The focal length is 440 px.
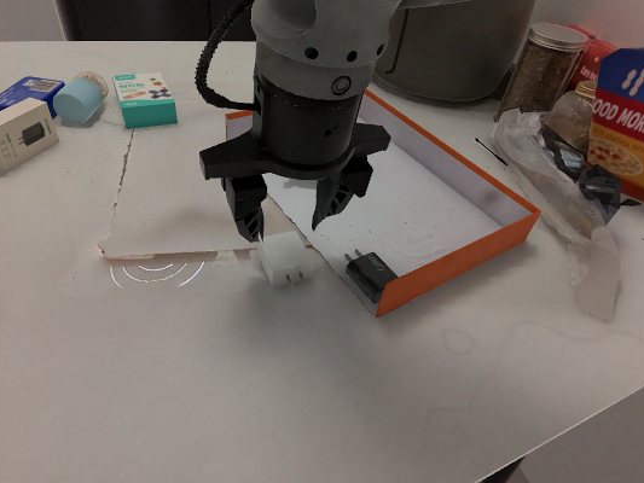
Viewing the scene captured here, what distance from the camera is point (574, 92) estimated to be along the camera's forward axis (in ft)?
1.987

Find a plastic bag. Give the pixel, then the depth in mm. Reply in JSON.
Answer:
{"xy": [593, 252], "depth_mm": 472}

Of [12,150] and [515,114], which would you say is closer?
[12,150]

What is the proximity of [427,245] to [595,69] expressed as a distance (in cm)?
41.7

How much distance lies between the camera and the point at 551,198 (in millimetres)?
541

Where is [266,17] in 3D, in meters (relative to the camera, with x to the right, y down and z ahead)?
(-0.031, -0.124, 0.243)

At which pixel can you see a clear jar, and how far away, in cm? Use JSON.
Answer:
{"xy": [539, 86], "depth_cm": 64.5}

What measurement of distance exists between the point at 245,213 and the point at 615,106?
0.446 meters

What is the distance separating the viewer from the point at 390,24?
682 millimetres

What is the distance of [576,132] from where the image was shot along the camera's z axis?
594mm

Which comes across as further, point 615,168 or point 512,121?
point 512,121

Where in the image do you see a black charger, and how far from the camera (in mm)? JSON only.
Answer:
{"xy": [371, 279], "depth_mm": 404}

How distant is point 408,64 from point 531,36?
175mm

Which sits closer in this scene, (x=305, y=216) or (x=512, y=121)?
(x=305, y=216)

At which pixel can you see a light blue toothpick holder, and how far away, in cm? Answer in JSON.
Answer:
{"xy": [77, 94], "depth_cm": 55.3}

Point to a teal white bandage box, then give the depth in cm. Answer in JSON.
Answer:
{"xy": [134, 94], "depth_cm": 58.8}

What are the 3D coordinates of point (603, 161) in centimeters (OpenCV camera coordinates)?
(36.1, -10.3, 56.6)

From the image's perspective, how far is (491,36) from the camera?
2.151 feet

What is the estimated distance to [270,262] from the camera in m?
0.406

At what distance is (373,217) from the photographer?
0.501m

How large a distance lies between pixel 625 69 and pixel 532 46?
18.6 centimetres

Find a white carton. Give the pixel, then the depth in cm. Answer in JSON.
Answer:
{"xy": [29, 124], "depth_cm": 49.6}

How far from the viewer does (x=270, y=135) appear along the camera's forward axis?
0.295 meters
